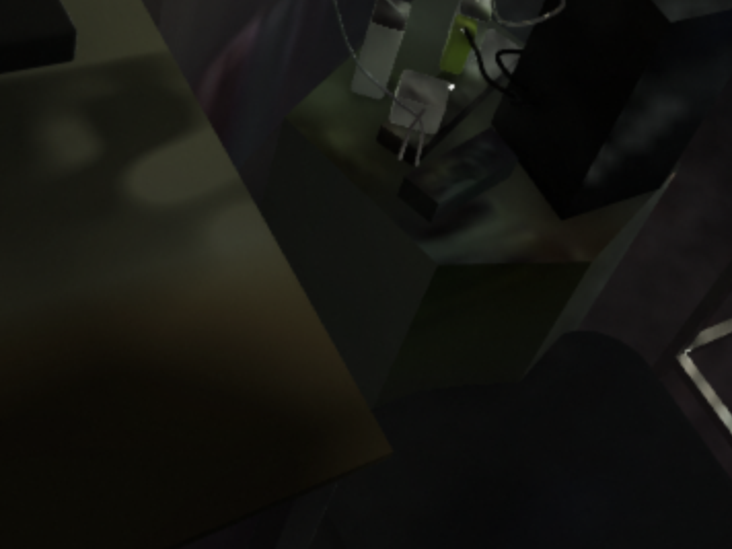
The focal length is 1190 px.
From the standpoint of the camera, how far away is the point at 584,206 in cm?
120.0

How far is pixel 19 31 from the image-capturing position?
2.498ft

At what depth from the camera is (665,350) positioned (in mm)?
1682

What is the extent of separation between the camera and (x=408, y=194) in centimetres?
115.9

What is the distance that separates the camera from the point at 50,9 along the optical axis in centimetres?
77.9

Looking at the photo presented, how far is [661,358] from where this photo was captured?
5.560 ft

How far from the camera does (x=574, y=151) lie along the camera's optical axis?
1.147m

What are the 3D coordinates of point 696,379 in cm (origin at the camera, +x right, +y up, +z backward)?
(46.5, -14.7, -164.9)

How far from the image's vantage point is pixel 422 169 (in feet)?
3.800

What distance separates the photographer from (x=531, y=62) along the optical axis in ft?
3.831
